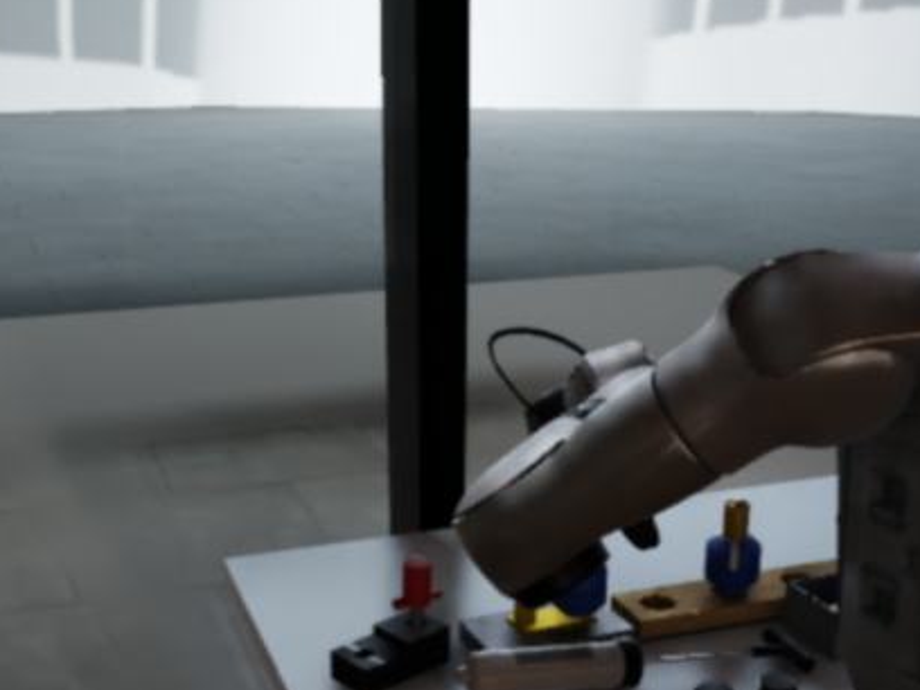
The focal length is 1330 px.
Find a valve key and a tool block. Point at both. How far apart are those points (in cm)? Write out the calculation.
Valve key: at (413, 587), depth ≈ 103.9 cm
Tool block: at (382, 661), depth ≈ 102.1 cm
Difference in the image plane ≈ 6.1 cm
Depth difference = 103.9 - 102.1 = 1.8 cm
Distance = √(difference in the image plane² + depth difference²) = √(6.1² + 1.8²) = 6.4 cm
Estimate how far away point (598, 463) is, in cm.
65.8
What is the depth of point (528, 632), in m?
1.069
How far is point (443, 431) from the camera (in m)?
1.314
